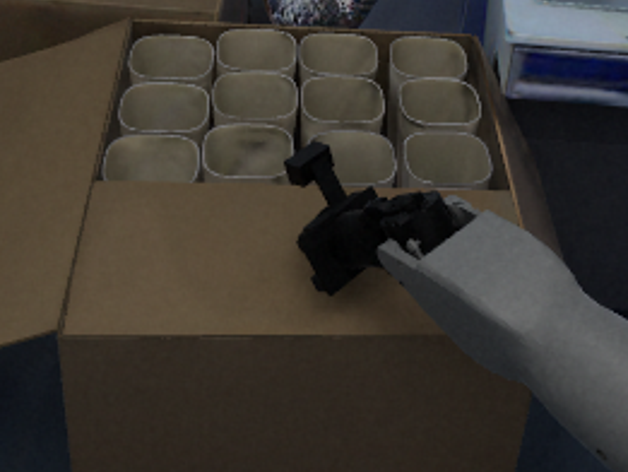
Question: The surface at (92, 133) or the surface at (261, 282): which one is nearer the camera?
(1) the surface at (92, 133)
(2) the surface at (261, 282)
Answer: (2) the surface at (261, 282)

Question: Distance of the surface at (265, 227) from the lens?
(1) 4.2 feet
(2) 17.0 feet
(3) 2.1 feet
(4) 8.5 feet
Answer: (1) 4.2 feet

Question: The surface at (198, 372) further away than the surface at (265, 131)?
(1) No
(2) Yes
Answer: (1) No

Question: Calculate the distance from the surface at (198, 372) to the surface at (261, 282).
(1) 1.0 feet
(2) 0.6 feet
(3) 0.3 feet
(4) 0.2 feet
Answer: (3) 0.3 feet

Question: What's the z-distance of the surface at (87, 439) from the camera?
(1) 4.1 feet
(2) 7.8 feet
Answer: (1) 4.1 feet

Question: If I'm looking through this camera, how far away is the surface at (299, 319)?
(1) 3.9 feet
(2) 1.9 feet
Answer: (1) 3.9 feet

